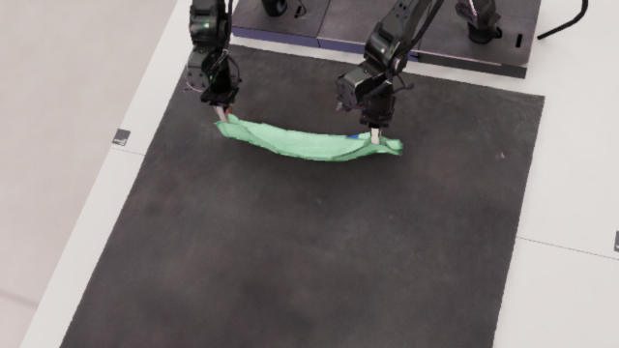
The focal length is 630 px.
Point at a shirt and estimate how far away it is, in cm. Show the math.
Pixel: (334, 151)
Edge pixels: (219, 130), (402, 154)
Span in pixels = sqrt((402 - 219)^2 + (154 - 130)^2) = 185 px
Real span ≈ 46.0 cm
Distance = focal length * real span / span in pixels = 630 * 46.0 / 185 = 156.6 cm
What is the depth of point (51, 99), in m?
2.82
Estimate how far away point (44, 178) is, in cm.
266.0
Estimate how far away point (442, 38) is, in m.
1.60
